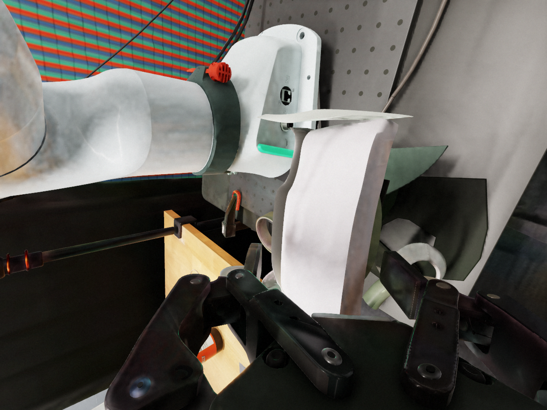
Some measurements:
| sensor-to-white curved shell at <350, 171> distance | 0.123 metres. |
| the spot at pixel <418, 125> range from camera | 0.288 metres. |
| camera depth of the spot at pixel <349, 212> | 0.121 metres. |
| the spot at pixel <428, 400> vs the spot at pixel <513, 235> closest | The spot at pixel <428, 400>. |
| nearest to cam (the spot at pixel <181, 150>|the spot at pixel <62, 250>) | The spot at pixel <181, 150>. |
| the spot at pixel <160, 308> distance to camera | 0.087 metres. |
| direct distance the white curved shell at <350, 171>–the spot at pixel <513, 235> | 1.099 metres. |
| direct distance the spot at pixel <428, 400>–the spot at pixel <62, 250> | 0.759 metres. |
